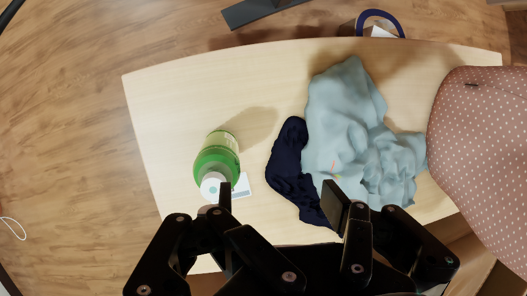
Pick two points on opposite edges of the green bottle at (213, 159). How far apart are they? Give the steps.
Actual size ~ 6.0 cm
Endpoints: (195, 159), (239, 159)
Size in the image = 239 - 195 = 44 px
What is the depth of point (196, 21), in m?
0.76
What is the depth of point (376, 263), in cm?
8.5
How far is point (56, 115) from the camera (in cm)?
87.0
